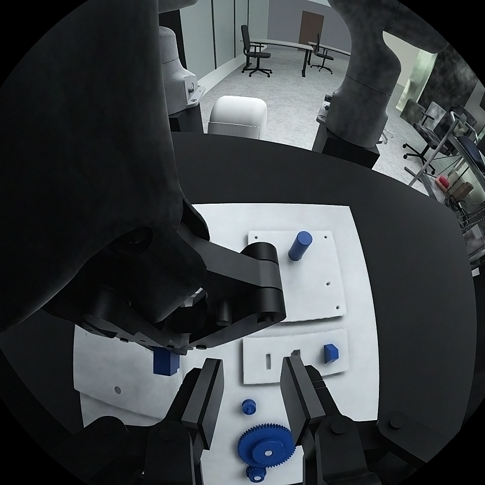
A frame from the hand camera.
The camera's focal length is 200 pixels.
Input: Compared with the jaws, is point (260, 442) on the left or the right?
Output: Right.
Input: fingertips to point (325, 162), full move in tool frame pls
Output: 5.9 inches right, 7.1 inches up and 10.8 inches forward.
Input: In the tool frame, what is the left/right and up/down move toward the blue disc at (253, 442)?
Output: 0.3 inches right and 6.0 inches down.
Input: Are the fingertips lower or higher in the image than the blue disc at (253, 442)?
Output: Higher.
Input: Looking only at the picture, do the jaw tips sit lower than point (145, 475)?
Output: No.
